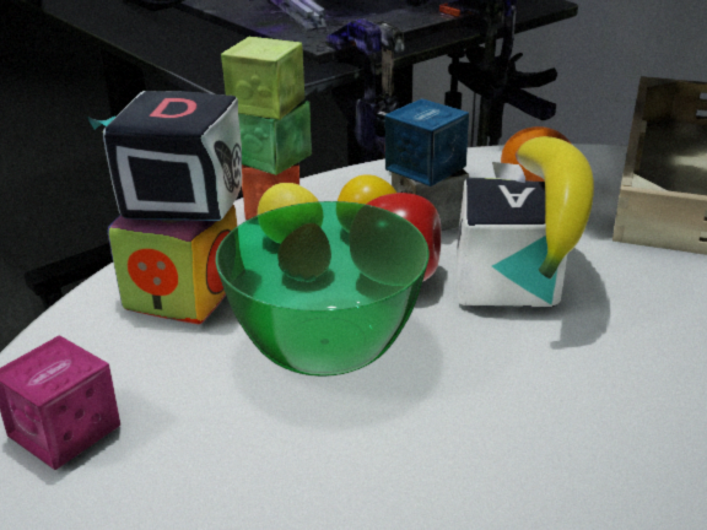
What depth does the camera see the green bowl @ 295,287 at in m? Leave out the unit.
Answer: 0.700
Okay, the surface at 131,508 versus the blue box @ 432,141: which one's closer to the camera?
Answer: surface at 131,508
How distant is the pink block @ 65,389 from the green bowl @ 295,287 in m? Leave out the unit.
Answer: 0.212
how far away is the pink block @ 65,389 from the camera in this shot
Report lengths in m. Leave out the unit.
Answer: 0.545
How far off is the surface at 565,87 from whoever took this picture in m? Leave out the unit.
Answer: 2.108
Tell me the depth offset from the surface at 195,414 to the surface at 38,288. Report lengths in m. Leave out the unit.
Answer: 1.318
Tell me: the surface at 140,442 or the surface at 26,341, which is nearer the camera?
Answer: surface at 140,442
